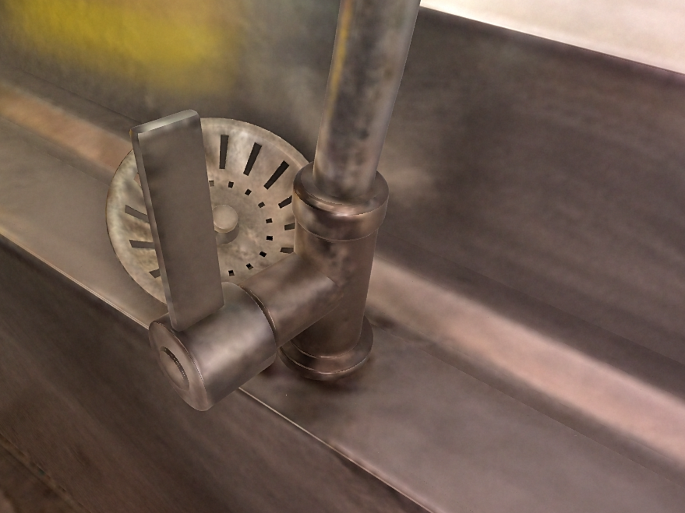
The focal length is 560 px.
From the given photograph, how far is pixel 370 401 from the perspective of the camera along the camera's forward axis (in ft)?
0.564

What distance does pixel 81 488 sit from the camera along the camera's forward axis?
1.105ft

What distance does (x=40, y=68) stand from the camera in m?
0.300

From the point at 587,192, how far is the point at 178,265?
12.8cm

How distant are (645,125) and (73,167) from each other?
0.230 m

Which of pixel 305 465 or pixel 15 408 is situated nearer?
pixel 305 465

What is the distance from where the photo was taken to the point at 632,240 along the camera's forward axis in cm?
17.5

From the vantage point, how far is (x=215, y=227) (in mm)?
202

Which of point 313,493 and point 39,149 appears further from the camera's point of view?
point 39,149

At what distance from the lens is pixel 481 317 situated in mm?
196

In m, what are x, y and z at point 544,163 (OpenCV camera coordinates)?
(0.064, -0.030, 0.178)

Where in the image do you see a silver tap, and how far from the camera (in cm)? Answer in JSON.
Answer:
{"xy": [305, 295], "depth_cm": 14.7}

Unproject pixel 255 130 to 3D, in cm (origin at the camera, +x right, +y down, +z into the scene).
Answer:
(-3.4, -4.9, 21.6)

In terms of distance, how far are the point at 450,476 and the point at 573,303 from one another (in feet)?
0.256

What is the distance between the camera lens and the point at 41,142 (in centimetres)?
27.1

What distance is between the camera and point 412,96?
7.54 inches

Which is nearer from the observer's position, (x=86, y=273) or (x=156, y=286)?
(x=156, y=286)

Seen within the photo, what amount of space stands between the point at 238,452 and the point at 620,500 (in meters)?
0.118
